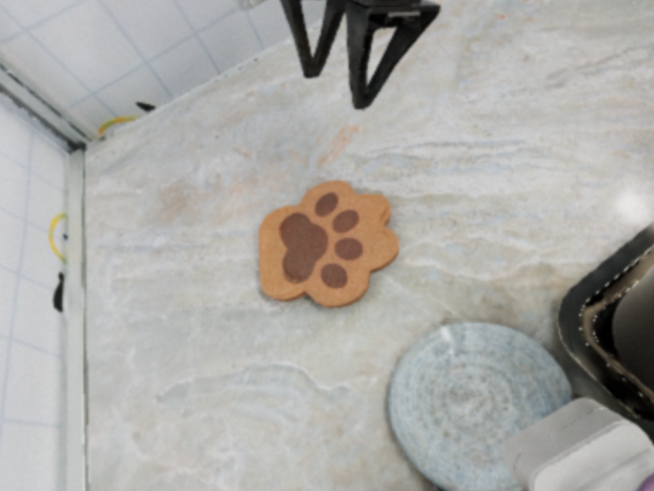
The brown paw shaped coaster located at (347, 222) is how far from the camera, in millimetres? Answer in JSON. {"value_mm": 350}
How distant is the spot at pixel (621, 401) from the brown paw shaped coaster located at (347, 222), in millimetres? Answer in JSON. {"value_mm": 216}
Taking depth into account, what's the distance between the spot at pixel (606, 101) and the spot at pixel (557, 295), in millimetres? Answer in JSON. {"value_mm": 172}
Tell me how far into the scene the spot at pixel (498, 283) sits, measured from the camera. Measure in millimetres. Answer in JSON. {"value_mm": 298}
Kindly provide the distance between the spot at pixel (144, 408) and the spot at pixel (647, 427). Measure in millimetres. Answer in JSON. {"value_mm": 337}
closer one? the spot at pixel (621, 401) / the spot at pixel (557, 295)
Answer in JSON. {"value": "spot at pixel (621, 401)"}
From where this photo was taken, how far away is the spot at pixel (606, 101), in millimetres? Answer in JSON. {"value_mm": 338}
